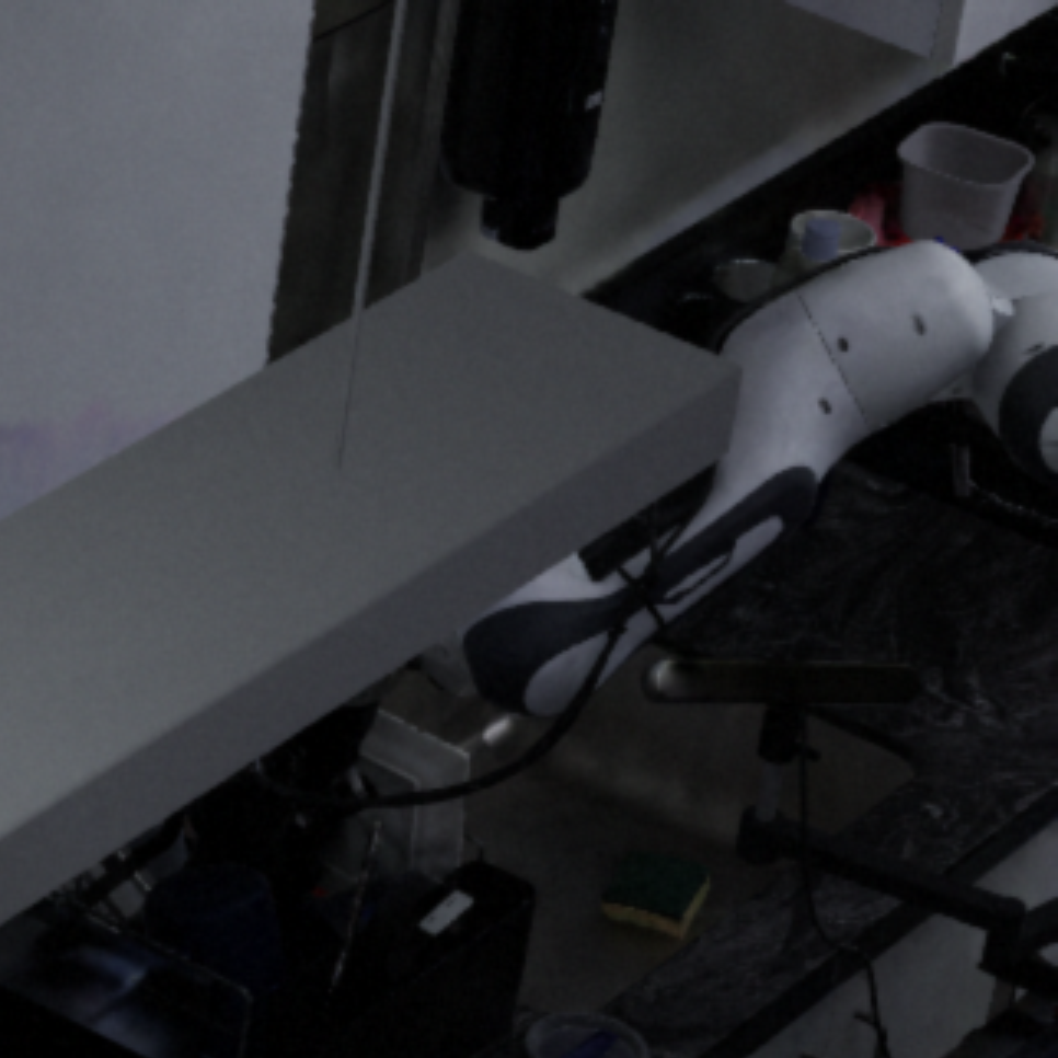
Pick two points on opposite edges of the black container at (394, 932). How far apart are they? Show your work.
Actual size ≈ 7.5 cm
Endpoints: (366, 962), (440, 884)
Size in pixels = √((440 − 366)² + (962 − 884)²) = 108 px
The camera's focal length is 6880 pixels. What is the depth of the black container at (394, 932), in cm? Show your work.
Distance from the camera = focal length × actual size / size in pixels = 6880 × 7.5 / 108 = 477.8 cm
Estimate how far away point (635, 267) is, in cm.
584.3
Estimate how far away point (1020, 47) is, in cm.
630.4
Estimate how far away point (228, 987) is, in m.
4.750
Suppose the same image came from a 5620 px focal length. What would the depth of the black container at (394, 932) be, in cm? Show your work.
Distance from the camera = focal length × actual size / size in pixels = 5620 × 7.5 / 108 = 390.3 cm
